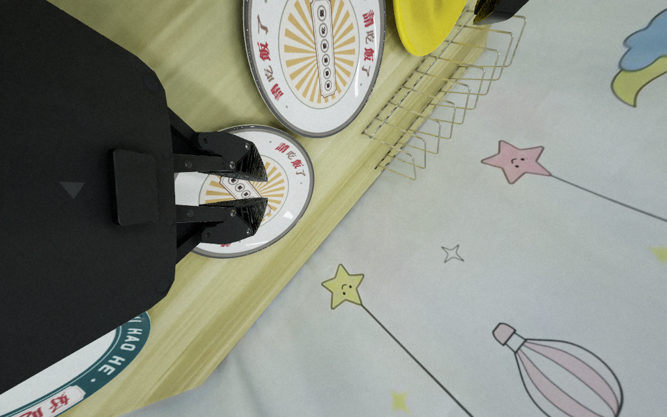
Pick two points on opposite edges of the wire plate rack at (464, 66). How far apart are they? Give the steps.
True size ≈ 13.3 cm
Edge pixels: (417, 65), (470, 110)
Apparent size = √((470 − 417)² + (110 − 65)²) = 70 px
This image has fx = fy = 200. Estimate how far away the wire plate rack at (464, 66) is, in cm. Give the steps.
Depth = focal length × true size / apparent size = 200 × 13.3 / 70 = 38.0 cm
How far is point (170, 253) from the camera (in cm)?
7.1
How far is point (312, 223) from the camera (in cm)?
38.0
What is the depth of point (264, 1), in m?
0.159
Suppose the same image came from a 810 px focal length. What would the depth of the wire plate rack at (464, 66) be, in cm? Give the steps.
Depth = focal length × true size / apparent size = 810 × 13.3 / 70 = 153.9 cm
